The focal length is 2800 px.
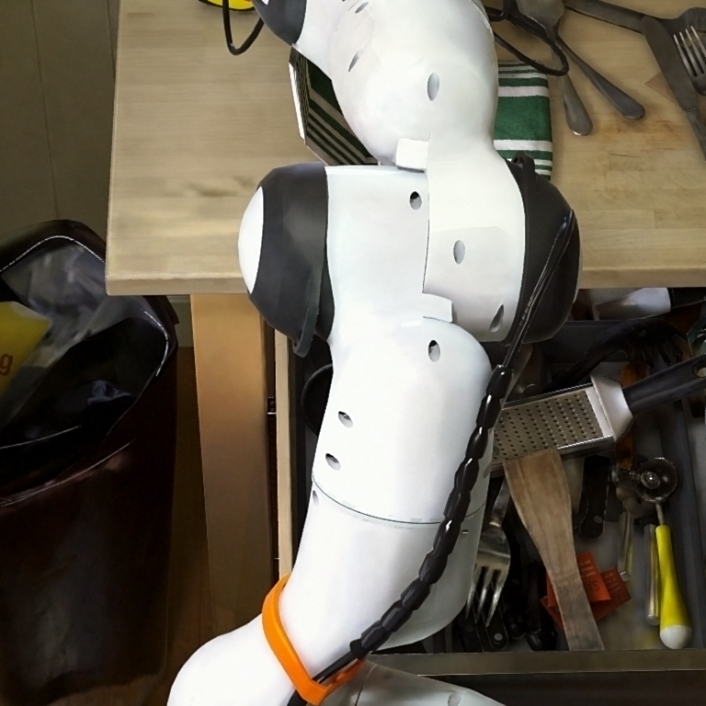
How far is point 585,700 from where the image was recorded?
7.176 feet

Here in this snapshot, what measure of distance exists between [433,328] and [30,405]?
1.26 metres

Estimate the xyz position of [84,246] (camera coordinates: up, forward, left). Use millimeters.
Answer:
(110, 2894, 278)

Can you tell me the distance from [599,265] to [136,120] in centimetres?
43.7

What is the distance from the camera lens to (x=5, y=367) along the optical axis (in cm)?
278.9

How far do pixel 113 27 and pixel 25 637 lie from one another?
0.70 metres

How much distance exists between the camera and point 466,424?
1.70 m

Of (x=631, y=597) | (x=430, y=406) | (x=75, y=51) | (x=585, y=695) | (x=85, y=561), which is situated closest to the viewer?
(x=430, y=406)

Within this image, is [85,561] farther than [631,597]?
Yes

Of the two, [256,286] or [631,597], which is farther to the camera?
[631,597]

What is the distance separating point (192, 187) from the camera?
2.43m

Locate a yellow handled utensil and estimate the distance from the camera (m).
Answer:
(670,598), 2.346 m

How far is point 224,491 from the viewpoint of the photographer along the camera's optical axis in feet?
8.66

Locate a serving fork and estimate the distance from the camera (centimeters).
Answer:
(497,558), 236.2 centimeters

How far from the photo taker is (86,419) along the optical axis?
2881 millimetres

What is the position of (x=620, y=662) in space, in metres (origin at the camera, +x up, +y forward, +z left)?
(-0.239, 2.163, -0.206)

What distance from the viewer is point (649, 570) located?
2375mm

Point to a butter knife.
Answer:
[677,78]

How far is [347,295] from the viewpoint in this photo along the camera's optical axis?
172.6 centimetres

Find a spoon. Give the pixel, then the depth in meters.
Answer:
[627, 108], 2.484 meters

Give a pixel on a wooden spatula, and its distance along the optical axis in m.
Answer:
(549, 487), 2.379 m

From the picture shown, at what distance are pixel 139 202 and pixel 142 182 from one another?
0.02m
